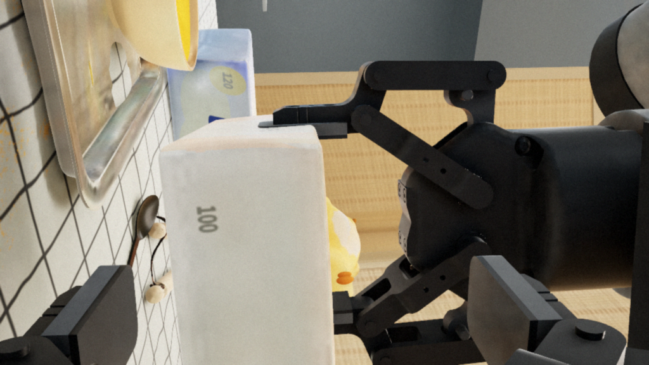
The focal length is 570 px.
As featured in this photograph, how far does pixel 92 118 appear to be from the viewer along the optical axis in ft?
1.251

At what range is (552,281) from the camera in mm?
240

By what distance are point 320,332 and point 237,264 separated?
0.038 m

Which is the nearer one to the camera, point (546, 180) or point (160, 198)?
point (546, 180)

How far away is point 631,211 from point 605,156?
24mm

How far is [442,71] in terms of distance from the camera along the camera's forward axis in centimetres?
23.7

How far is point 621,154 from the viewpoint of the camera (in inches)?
9.27

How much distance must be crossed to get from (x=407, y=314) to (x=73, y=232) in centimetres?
104.5

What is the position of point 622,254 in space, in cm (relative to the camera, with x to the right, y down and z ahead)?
(12.1, 2.9, 23.2)

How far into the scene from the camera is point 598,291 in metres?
1.372

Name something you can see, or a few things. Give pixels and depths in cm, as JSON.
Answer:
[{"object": "black spoon", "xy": [143, 219], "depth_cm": 49.5}, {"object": "silver metal tray", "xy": [91, 137], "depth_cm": 37.9}]

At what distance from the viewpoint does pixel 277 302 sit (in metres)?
0.195

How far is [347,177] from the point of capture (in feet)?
4.980

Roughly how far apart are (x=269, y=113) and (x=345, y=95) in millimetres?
206

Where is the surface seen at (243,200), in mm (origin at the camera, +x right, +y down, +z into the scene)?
(-26, 6, 186)

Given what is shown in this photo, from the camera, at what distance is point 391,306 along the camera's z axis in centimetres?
25.6

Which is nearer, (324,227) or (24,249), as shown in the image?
(324,227)
